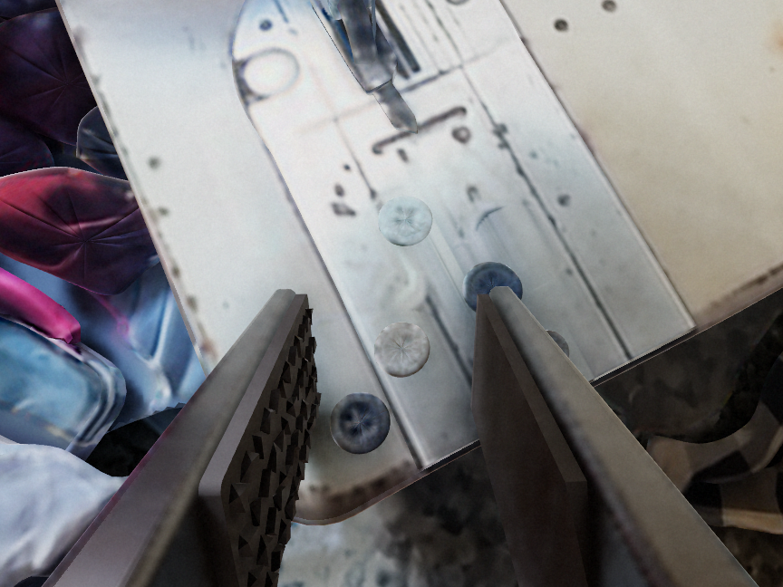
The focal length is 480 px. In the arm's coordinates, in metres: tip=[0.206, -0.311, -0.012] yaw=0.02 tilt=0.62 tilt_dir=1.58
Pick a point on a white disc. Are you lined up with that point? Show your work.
White disc: at (409, 216)
Spot straight below the gripper: (394, 356)
Offset right in the picture ~ 0.004 m
Offset up in the picture ~ 0.030 m
Picture right, in the arm's axes = (cos(yaw), sin(yaw)) = (cos(0.02), sin(0.02)) = (1.000, 0.020)
Picture up, in the arm's axes = (-sin(yaw), cos(yaw)) = (-0.020, 1.000)
Move = offset right * picture right + offset up * picture up = 0.004 * (1.000, 0.020) + 0.030 * (-0.020, 1.000) = (0.003, 0.030) m
New position = tip + move = (0.206, -0.311) + (0.003, 0.030) = (0.209, -0.281) m
Distance to move = sqrt(0.003**2 + 0.030**2) = 0.030 m
Lined up (within 0.02 m)? 0.030 >= 0.02, so no
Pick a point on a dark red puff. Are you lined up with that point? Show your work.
Dark red puff: at (21, 206)
Spot straight below the gripper: (394, 356)
Offset right in the picture ~ -0.091 m
Offset up in the picture ~ 0.042 m
Picture right, in the arm's axes = (cos(yaw), sin(yaw)) = (cos(0.02), sin(0.02)) = (1.000, 0.020)
Picture up, in the arm's axes = (-sin(yaw), cos(yaw)) = (-0.020, 1.000)
Move = offset right * picture right + offset up * picture up = -0.091 * (1.000, 0.020) + 0.042 * (-0.020, 1.000) = (-0.092, 0.040) m
New position = tip + move = (0.206, -0.311) + (-0.092, 0.040) = (0.114, -0.271) m
Distance to move = sqrt((-0.092)**2 + 0.040**2) = 0.100 m
Lined up (within 0.02 m)? 0.100 >= 0.02, so no
